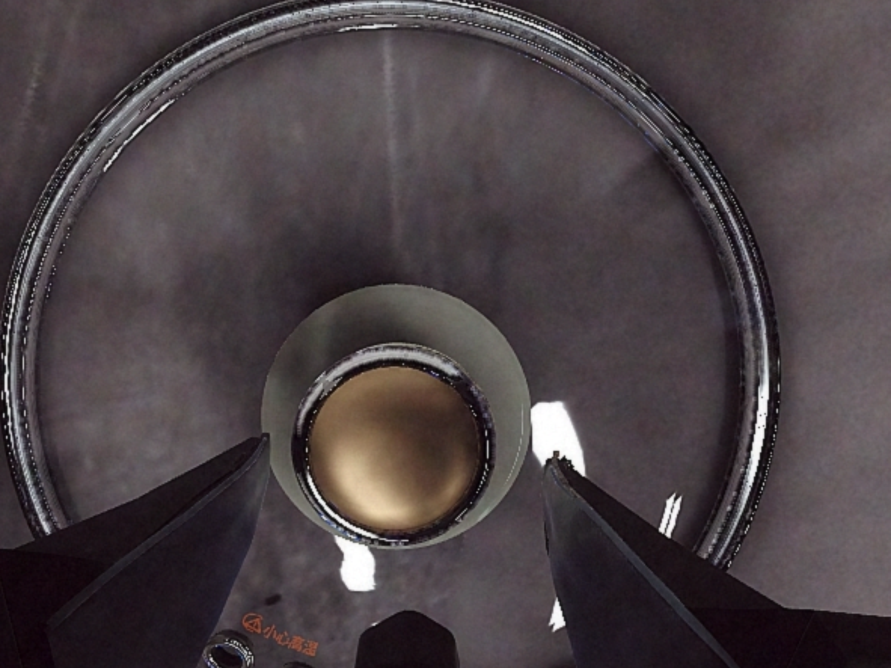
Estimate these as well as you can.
Would you say the spot at pixel (857, 534) is left or right of the gripper? Answer in a sentence. -> The spot at pixel (857, 534) is positioned to the gripper's right.
Gripper needs to face the spot at pixel (324, 332). What's the shift across and up/down? Give it in mm. Answer in a sentence. -> The sideways and vertical offset from the gripper's axis to the spot at pixel (324, 332) is 21 mm to the left and 22 mm up.
How far to go forward till I'm level with the spot at pixel (324, 332)? Give it in mm. Answer in a sentence. -> Ignoring sideways offset, the spot at pixel (324, 332) is ahead of the fingertips along the gripper's axis by 29 mm.
Give the vertical distance between the gripper's pointing direction and the spot at pixel (857, 534) in the hand-mounted camera view. Give it in mm. Answer in a sentence. -> The up/down move of the end effector in its own frame that lines it up with the spot at pixel (857, 534) is 57 mm down.
